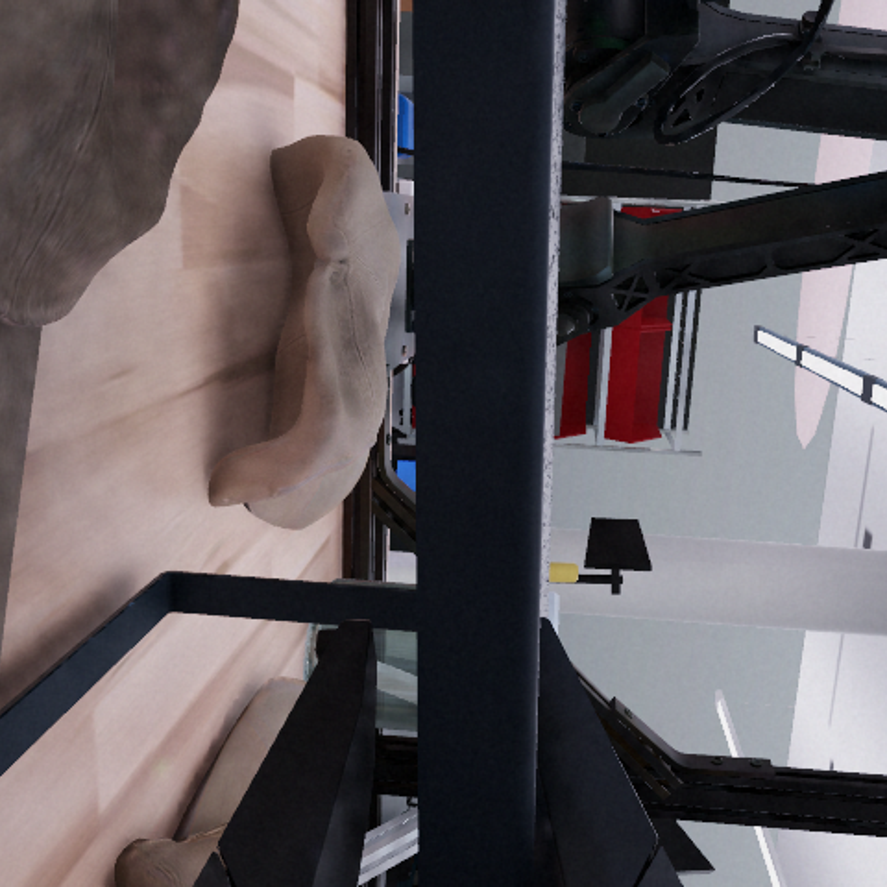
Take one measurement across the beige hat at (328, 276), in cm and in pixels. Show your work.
Actual size ≈ 20.1 cm
Edge pixels: (281, 528), (354, 140)
Apparent size = √((354 - 281)² + (528 - 140)²) = 395 px
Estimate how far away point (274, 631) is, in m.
0.503
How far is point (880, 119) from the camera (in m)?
0.457
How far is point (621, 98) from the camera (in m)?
0.429
